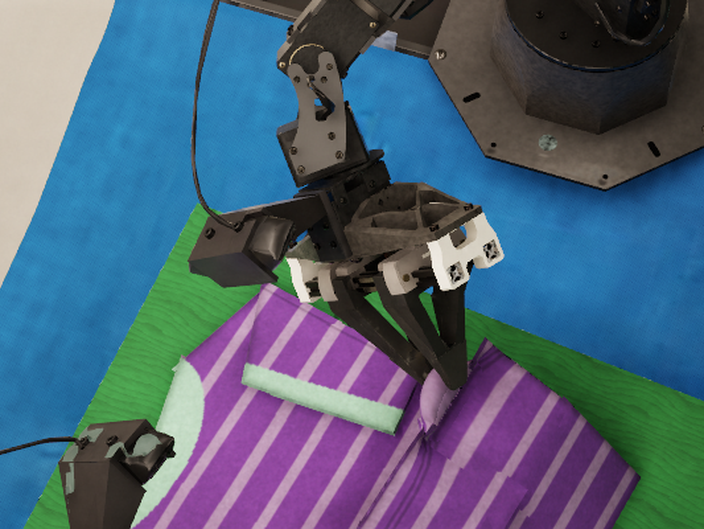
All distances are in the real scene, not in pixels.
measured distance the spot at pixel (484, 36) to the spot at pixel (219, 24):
0.18 m.
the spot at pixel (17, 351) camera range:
2.26 m.
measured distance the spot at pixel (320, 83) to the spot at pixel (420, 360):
0.19 m.
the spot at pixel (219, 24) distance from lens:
2.37 m.
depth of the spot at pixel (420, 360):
2.07 m.
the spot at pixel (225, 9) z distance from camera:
2.37 m.
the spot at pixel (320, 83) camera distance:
1.99 m.
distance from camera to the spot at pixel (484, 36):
2.35 m.
